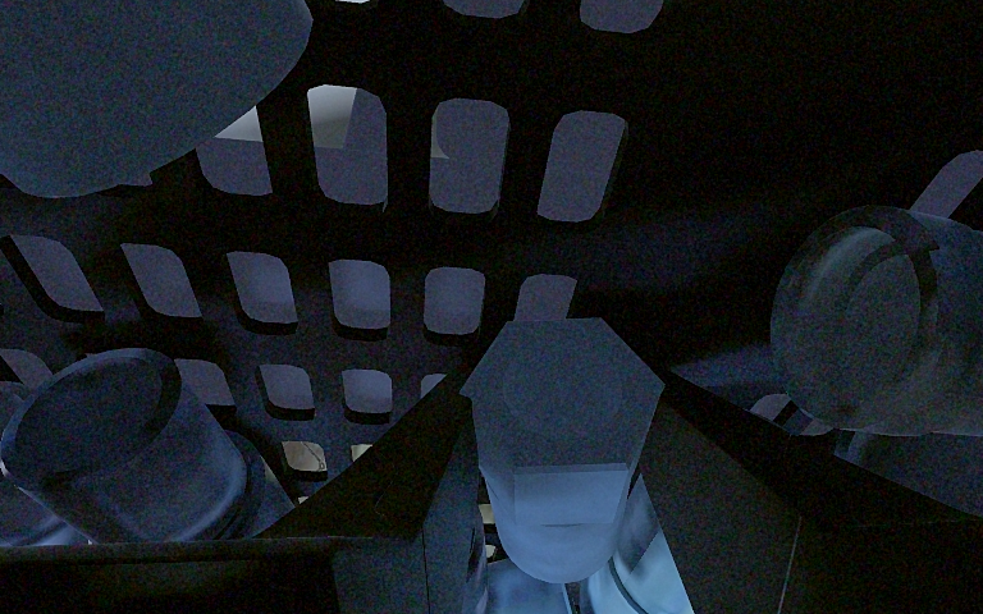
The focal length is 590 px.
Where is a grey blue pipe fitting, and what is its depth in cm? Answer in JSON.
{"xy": [585, 452], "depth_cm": 8.4}
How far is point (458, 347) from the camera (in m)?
0.108
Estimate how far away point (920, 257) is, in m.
0.070
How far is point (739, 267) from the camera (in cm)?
9.4
